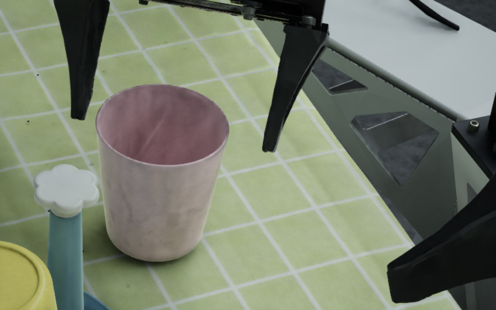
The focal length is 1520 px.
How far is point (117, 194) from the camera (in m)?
0.854
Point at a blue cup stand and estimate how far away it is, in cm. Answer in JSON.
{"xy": [64, 205], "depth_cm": 71.5}
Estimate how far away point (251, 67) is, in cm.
105.1
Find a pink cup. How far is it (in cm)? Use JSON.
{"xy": [187, 144], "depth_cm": 90.2}
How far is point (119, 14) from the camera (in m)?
1.085
